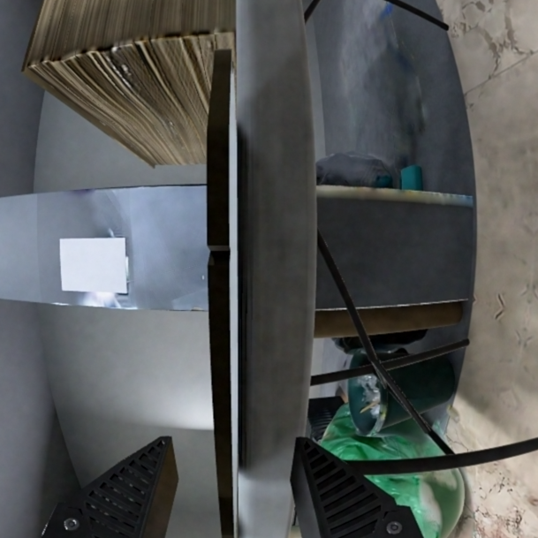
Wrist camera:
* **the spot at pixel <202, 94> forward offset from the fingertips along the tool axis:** 26.9 cm.
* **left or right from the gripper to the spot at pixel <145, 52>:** Left.
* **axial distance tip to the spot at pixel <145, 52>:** 16.2 cm.
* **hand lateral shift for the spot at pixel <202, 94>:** Left 4.1 cm.
